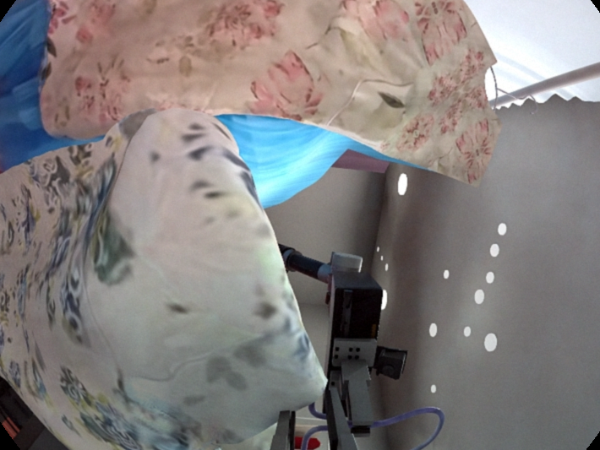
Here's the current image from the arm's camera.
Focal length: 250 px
From where the picture was taken, the purple hanger at (386, 423) is about 12.2 centimeters away.
From where the picture was taken, the white rack at (548, 85) is about 24.8 centimeters away.
From where the picture was taken, point (269, 350) is about 11.3 centimeters away.
From where the picture was taken, point (507, 337) is about 112.8 centimeters away.
From where the picture was taken, point (526, 318) is about 100.2 centimeters away.
From where the picture was taken, point (275, 385) is about 11.0 centimeters away.
The Euclidean distance from the purple hanger at (386, 423) to point (44, 148) measures 68.8 centimeters.
